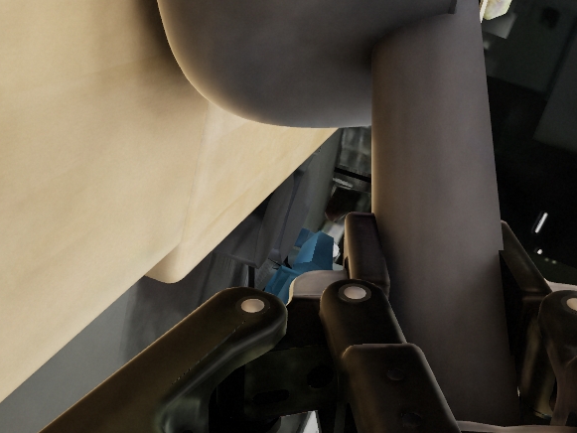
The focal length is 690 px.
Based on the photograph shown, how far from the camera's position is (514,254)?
147mm

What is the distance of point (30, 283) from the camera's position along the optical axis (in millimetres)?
193

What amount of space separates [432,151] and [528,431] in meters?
0.079

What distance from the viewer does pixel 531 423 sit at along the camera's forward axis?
128mm

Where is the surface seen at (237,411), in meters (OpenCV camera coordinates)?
(-0.009, 0.035, 0.122)

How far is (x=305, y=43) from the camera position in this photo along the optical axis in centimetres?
18.6

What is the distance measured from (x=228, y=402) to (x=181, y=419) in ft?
0.081

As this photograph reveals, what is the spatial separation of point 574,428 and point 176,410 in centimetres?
5.7

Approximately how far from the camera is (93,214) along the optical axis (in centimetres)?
21.8

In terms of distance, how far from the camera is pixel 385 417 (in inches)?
3.44

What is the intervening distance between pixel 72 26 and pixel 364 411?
0.127 meters

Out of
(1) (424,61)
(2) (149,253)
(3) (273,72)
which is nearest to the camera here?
(1) (424,61)

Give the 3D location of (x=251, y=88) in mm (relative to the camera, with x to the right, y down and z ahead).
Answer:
(-11, -38, 207)

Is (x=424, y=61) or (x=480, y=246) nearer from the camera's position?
(x=480, y=246)

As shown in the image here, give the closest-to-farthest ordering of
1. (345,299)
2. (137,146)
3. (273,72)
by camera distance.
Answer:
(345,299)
(273,72)
(137,146)

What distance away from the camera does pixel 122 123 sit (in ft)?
0.712

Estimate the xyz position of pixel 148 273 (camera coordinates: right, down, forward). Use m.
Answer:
(-0.068, 0.028, 0.337)

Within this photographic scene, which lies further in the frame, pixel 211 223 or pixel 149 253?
pixel 211 223

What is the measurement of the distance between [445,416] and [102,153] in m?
0.151

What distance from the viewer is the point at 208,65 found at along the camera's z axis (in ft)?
0.660

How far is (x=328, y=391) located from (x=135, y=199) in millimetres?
142

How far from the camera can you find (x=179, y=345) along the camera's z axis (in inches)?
4.22

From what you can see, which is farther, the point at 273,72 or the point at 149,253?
the point at 149,253
